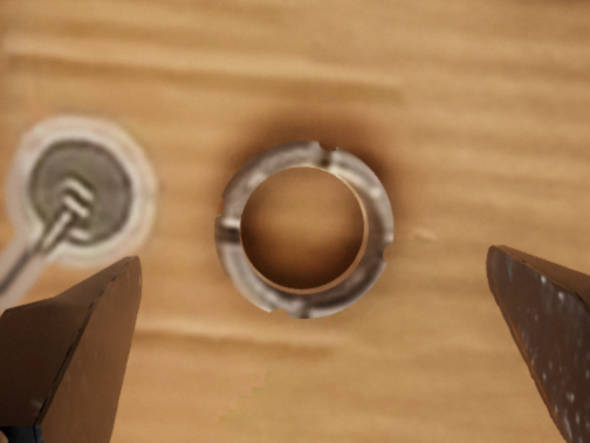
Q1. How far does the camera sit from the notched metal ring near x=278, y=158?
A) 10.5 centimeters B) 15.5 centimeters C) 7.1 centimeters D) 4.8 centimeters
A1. B) 15.5 centimeters

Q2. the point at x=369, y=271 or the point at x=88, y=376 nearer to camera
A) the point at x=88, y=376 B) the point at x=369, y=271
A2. A) the point at x=88, y=376

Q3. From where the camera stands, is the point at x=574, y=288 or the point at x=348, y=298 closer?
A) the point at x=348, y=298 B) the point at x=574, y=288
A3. B) the point at x=574, y=288

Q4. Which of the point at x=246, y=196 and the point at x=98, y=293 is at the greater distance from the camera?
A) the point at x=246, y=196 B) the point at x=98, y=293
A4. A) the point at x=246, y=196

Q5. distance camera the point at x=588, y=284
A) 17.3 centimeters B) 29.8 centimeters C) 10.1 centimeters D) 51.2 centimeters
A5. C) 10.1 centimeters

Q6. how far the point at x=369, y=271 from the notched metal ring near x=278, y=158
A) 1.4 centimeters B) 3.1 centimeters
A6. B) 3.1 centimeters

